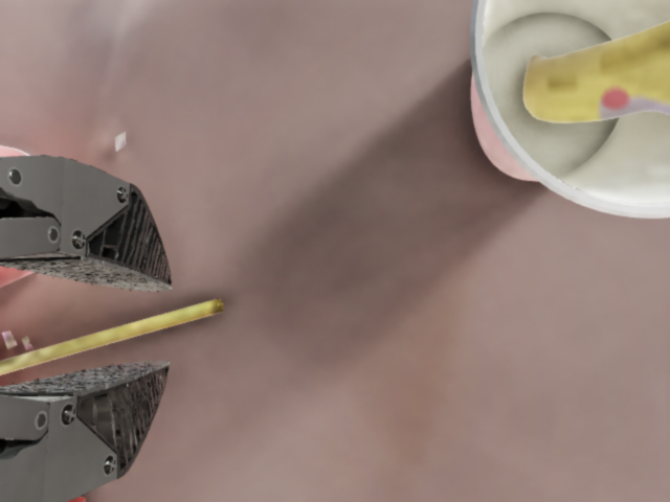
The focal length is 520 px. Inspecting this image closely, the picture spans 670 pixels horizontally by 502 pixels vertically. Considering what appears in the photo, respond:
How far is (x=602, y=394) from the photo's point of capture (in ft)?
0.655

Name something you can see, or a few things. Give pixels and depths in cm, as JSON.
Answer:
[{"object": "yellow glue stick", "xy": [639, 78], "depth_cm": 12.7}, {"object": "yellow straw", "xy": [168, 318], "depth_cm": 21.8}]

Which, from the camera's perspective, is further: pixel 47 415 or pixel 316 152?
pixel 316 152

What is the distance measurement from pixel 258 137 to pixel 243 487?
154 millimetres

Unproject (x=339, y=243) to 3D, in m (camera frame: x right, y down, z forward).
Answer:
(0.002, -0.003, 0.208)

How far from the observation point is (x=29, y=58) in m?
0.220

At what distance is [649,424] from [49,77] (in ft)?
0.906

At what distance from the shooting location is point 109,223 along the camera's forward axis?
0.469ft

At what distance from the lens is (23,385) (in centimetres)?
14.0

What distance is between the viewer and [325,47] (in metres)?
0.197

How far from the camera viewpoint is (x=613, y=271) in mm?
192

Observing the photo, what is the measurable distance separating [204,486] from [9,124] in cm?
18.1

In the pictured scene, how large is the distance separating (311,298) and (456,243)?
62 mm

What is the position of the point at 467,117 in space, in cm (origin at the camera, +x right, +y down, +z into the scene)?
(4.9, -4.9, 19.2)

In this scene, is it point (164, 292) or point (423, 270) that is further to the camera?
point (164, 292)

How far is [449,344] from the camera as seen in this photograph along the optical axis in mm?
207

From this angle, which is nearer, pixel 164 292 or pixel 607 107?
pixel 607 107

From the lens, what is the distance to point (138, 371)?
0.162 meters
